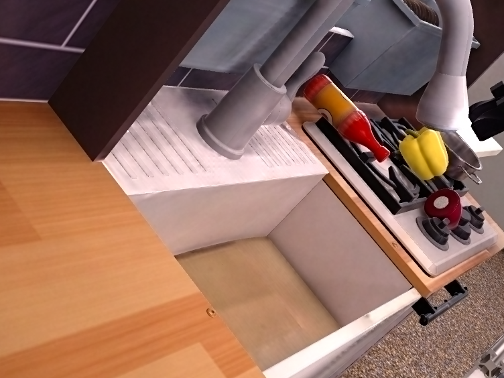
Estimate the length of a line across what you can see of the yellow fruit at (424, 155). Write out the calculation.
Real size ≈ 5.7 cm
Edges: (415, 131), (433, 176)
Apparent size = √((433 − 415)² + (176 − 131)²) = 48 px
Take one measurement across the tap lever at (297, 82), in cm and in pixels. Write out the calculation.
Real size ≈ 7.8 cm
Edges: (269, 125), (319, 51)
Apparent size = √((319 − 269)² + (125 − 51)²) = 89 px
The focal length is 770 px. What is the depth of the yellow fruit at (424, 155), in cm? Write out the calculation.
Distance from the camera = focal length × real size / apparent size = 770 × 5.7 / 48 = 91.4 cm
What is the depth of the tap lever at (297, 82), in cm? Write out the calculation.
Distance from the camera = focal length × real size / apparent size = 770 × 7.8 / 89 = 67.5 cm
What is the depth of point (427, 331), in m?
2.05
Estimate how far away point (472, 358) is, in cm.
212.5
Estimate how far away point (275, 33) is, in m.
0.65
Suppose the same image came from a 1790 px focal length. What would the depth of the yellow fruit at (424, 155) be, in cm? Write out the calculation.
Distance from the camera = focal length × real size / apparent size = 1790 × 5.7 / 48 = 212.6 cm
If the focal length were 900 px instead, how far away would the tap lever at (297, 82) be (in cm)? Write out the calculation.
Distance from the camera = focal length × real size / apparent size = 900 × 7.8 / 89 = 78.9 cm
